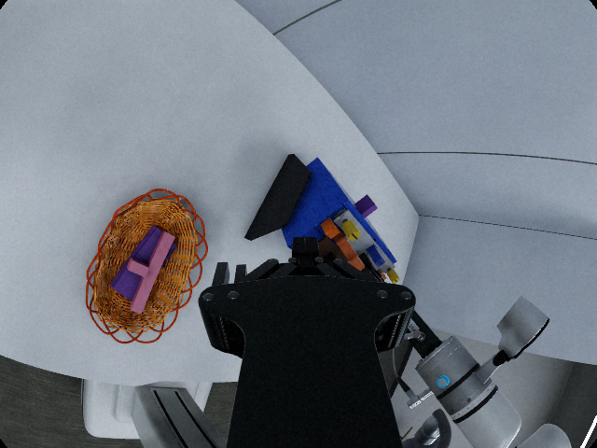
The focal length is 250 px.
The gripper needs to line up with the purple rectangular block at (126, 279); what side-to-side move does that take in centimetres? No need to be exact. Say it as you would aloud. Nineteen centimetres left
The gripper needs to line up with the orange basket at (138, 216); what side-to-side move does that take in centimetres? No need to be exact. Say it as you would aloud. Eighteen centimetres left
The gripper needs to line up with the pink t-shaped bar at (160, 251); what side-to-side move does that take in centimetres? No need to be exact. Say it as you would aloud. Sixteen centimetres left
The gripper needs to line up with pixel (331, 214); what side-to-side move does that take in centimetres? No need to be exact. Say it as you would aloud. Three centimetres right
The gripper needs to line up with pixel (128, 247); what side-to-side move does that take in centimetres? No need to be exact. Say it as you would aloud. Twenty centimetres left
